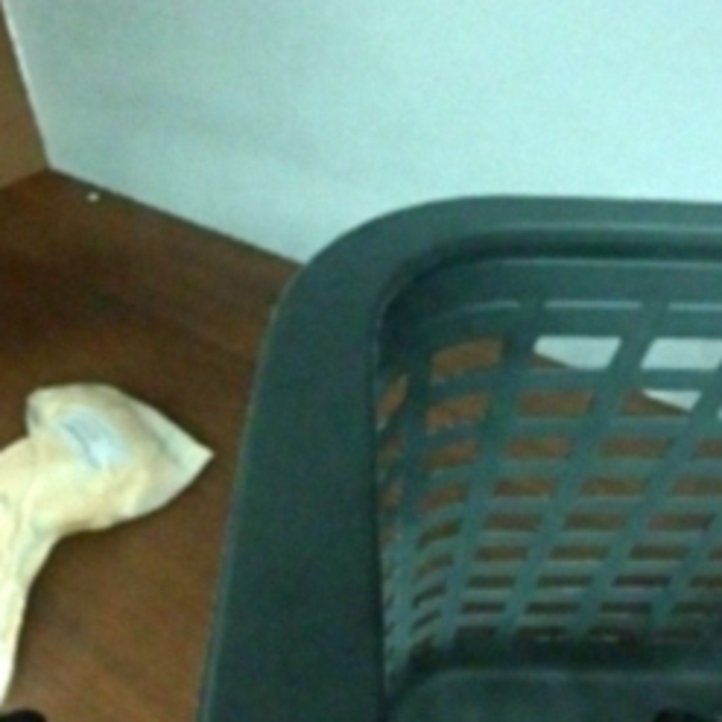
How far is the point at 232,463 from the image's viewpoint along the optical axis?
418 mm

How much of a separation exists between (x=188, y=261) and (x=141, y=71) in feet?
0.657

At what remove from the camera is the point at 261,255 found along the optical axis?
607 mm

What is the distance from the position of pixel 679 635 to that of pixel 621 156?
0.309 metres

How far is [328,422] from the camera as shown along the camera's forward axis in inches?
3.78

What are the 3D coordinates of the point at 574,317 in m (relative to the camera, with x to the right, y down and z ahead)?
(0.061, -0.014, 0.168)

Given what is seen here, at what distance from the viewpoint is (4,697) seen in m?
0.303

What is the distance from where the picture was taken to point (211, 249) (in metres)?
0.608

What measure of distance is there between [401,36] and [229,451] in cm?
34.0

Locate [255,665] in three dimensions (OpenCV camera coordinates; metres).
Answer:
(-0.013, 0.036, 0.070)

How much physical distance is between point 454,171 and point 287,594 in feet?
1.420

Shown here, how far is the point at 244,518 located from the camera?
0.271 ft

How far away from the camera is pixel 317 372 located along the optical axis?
0.341 ft

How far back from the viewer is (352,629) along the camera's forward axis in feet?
0.242

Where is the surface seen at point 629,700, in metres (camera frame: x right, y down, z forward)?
(0.134, 0.171, 0.311)

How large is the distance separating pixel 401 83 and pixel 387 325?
1.185 feet

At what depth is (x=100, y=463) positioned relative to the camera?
1.213ft
